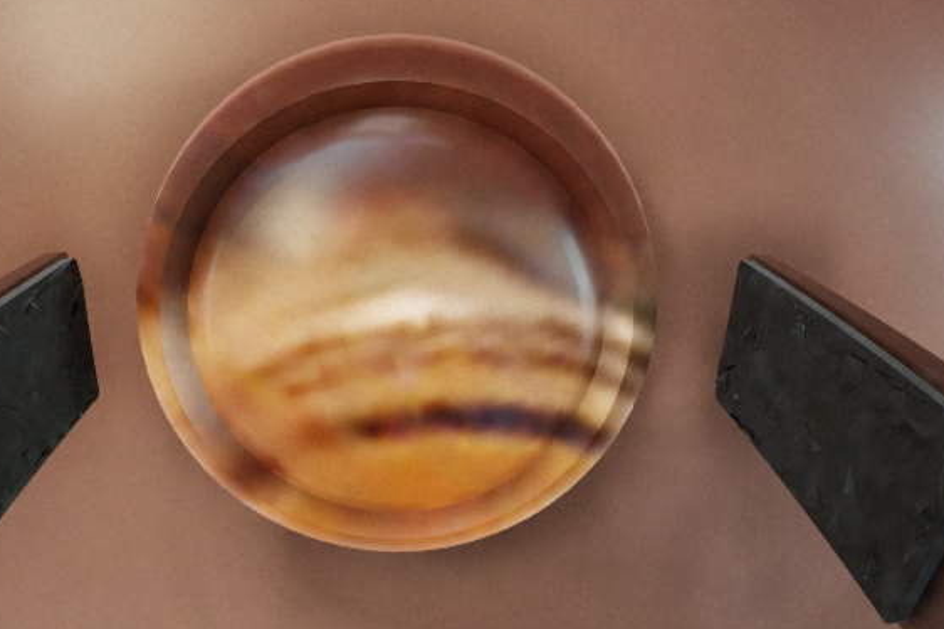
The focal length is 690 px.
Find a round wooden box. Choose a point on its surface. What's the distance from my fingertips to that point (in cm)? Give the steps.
Where the fingertips would meet: pixel (407, 325), depth ≈ 9.5 cm
Round wooden box: pixel (449, 328), depth ≈ 7.2 cm
Forward = object depth − fingertip depth = 7.2 − 9.5 = -2.3 cm
Right of the fingertips ≈ 0.4 cm
Down from the fingertips ≈ 0.2 cm
Straight-line distance = √(forward² + right² + down²) = √((-2.3)² + 0.4² + 0.2²) = 2.3 cm
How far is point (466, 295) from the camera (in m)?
0.072
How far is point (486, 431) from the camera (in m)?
0.078
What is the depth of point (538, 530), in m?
0.131
